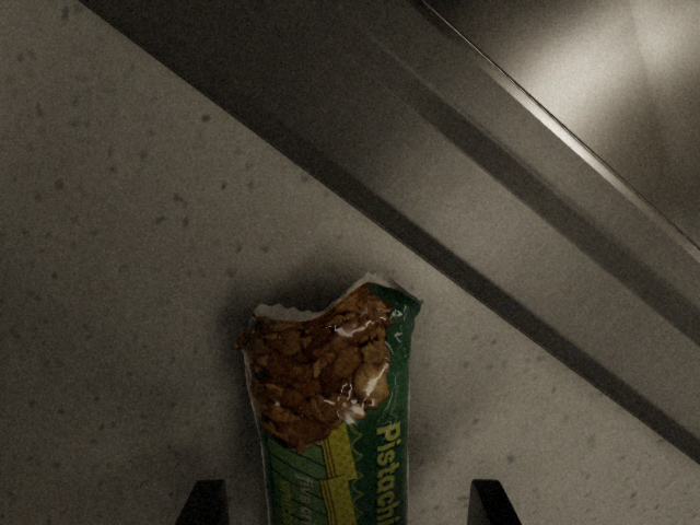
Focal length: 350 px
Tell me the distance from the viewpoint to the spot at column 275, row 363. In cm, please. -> Roughly 8.1 cm from the viewpoint.
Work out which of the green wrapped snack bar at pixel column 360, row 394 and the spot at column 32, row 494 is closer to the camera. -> I'd say the green wrapped snack bar at pixel column 360, row 394.
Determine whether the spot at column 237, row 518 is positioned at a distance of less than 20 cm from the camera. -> Yes
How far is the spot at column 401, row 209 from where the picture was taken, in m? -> Depth: 0.092 m.
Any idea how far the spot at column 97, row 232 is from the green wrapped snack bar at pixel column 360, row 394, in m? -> Somewhere around 0.084 m.
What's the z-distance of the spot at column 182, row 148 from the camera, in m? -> Depth: 0.092 m.
